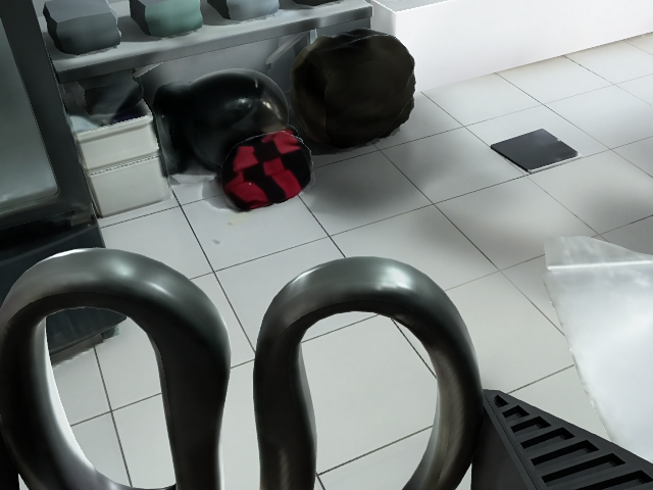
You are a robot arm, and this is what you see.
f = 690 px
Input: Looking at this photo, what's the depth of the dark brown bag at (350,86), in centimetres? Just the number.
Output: 191.8
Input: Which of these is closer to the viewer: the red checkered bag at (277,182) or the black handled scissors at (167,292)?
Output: black handled scissors
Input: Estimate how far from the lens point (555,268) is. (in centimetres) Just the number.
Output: 32.7
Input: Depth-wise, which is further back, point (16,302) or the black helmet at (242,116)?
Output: black helmet at (242,116)
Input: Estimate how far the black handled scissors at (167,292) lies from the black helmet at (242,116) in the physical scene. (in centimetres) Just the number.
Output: 179.2
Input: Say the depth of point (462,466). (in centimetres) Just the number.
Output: 12.4
